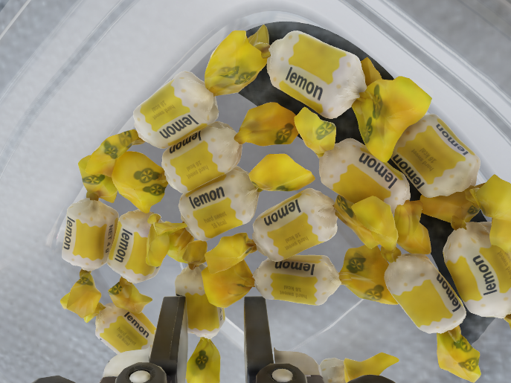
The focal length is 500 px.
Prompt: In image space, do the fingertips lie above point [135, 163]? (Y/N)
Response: N

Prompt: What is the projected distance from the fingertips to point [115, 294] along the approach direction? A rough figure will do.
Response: 1 centimeter

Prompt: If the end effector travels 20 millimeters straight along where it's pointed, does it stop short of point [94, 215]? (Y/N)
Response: N

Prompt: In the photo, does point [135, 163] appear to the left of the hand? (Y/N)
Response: Y

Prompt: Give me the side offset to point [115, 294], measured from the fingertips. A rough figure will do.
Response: Left by 3 centimeters

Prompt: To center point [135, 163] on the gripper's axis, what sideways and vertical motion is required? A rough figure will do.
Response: Left by 2 centimeters, then up by 5 centimeters

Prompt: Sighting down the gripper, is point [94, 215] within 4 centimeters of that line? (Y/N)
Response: N

